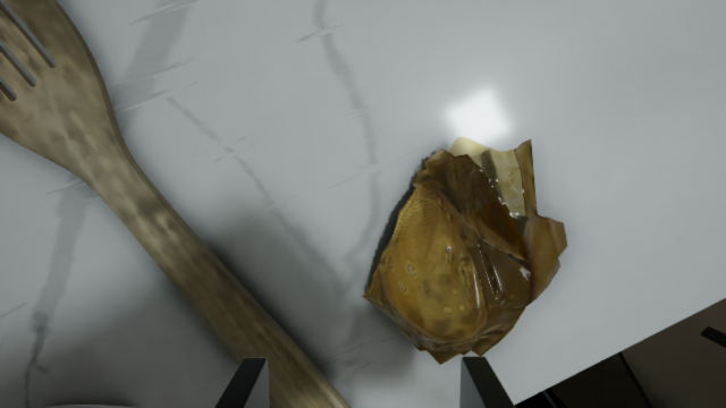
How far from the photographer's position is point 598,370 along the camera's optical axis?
1.181m

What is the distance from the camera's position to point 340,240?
20.8 cm

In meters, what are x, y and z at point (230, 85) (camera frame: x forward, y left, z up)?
(0.199, 0.062, 0.055)

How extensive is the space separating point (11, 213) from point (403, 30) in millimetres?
207

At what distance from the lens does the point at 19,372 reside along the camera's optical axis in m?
0.216

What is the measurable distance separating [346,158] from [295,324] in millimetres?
87

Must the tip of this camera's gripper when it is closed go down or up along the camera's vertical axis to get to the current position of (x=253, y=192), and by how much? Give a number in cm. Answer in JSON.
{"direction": "up", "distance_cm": 6.2}

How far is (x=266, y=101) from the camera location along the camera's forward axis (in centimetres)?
20.0

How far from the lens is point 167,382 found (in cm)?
21.7

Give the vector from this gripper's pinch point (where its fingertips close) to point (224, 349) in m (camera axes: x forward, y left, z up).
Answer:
(0.078, 0.070, -0.017)

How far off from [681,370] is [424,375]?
1338 mm

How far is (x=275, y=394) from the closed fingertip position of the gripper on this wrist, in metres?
0.091

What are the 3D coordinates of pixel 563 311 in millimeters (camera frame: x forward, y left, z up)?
(212, -100, -53)

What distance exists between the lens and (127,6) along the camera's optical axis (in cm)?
19.5

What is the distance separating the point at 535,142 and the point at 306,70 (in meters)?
0.113

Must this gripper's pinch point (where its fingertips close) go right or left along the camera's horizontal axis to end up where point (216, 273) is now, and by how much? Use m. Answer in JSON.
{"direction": "left", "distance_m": 0.069}

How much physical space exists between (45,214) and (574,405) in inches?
53.40

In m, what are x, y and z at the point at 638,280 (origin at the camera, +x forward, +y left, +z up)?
(0.210, -0.136, -0.038)

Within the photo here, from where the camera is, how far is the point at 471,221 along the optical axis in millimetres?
169

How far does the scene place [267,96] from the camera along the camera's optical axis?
200 millimetres

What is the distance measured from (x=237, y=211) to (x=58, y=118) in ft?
0.294

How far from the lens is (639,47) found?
0.197 m
